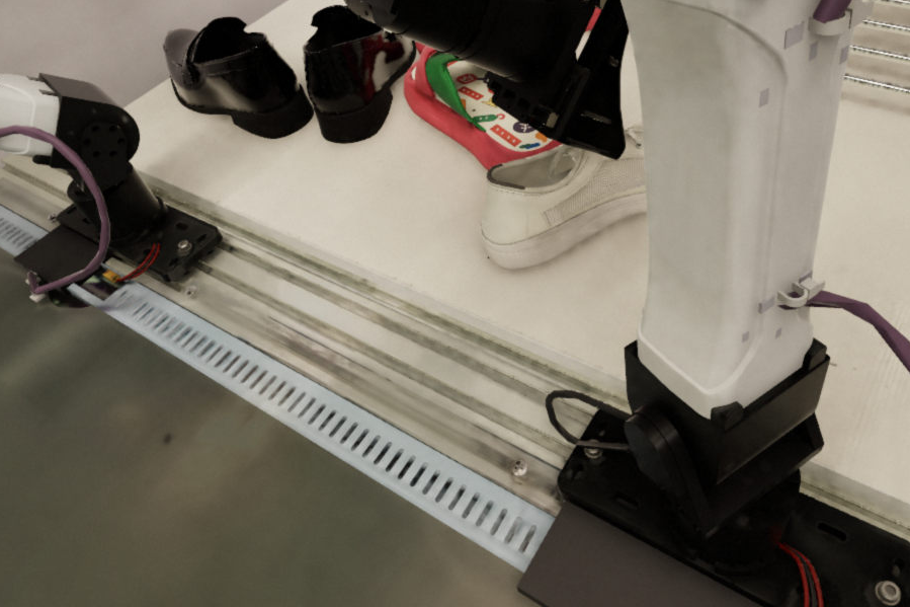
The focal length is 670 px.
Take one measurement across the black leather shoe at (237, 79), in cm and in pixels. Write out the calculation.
Physical size: about 10.8 cm
Edges: (224, 114), (256, 32)
Apparent size = sqrt((256 - 224)^2 + (114 - 32)^2) = 88 px
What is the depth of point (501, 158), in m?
0.65
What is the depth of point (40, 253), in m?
0.69
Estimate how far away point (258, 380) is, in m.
0.54
